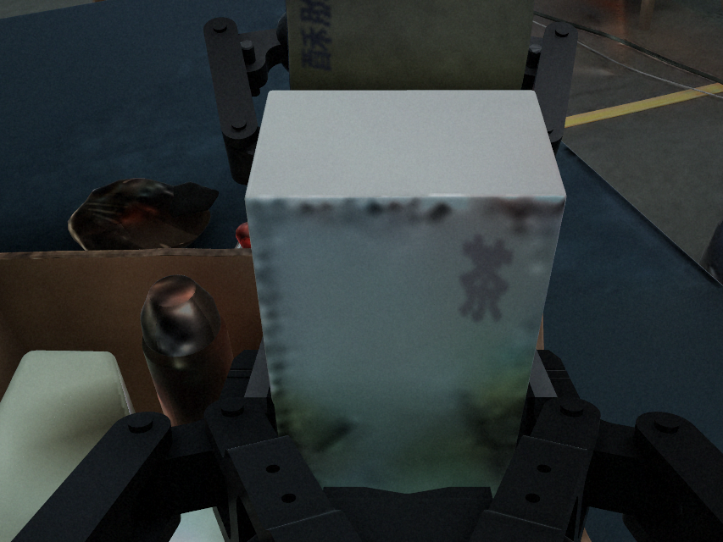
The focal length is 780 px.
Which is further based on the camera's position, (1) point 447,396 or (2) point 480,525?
(1) point 447,396

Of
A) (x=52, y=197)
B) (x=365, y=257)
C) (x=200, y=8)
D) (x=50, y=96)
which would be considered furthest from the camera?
(x=200, y=8)

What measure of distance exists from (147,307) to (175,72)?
51.7 cm

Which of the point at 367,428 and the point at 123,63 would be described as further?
the point at 123,63

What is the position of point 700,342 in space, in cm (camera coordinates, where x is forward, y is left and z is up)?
(46.2, -20.3, -4.3)

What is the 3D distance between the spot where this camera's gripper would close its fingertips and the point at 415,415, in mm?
33

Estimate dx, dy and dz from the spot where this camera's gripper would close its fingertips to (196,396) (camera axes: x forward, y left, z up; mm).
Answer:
(86, 72, -22)

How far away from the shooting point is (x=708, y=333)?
0.468 m

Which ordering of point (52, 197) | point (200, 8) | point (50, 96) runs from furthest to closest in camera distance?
1. point (200, 8)
2. point (50, 96)
3. point (52, 197)

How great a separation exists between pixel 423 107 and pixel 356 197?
0.110ft

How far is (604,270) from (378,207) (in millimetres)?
407

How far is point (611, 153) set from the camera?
194.4 cm

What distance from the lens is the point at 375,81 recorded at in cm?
18.3

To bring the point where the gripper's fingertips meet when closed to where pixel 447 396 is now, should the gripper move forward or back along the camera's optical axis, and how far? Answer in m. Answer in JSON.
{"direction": "back", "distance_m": 0.037}

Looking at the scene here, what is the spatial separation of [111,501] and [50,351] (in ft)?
0.641

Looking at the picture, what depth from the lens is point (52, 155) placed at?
0.639 meters

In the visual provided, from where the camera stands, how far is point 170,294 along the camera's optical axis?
0.274m

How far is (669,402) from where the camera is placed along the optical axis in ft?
1.410

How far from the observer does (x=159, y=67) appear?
2.459 ft

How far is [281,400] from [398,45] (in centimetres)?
8.5

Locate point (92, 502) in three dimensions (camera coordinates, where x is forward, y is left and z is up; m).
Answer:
(0.138, 0.047, -0.041)

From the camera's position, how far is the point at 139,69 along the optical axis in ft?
2.450

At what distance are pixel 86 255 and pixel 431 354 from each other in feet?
0.600

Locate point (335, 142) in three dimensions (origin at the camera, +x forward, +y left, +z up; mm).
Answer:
(149, 5, 25)

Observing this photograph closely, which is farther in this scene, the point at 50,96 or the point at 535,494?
the point at 50,96

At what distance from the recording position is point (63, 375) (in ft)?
1.001

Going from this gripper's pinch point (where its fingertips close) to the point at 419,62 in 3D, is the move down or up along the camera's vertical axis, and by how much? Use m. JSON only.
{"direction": "up", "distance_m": 0.074}
